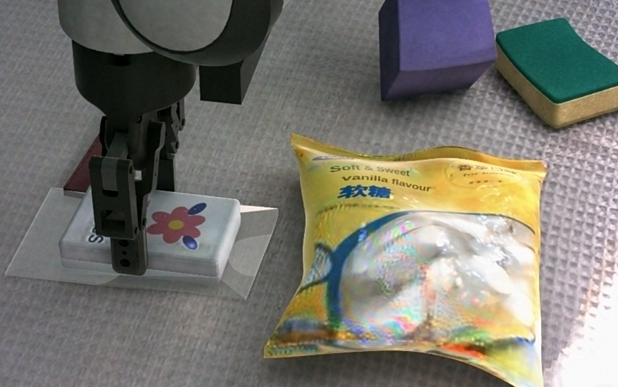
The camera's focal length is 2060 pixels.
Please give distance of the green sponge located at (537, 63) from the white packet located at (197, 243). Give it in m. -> 0.31 m
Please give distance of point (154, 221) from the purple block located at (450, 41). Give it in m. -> 0.25 m
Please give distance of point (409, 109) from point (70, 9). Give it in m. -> 0.35 m
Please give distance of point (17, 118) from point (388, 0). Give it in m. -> 0.28 m
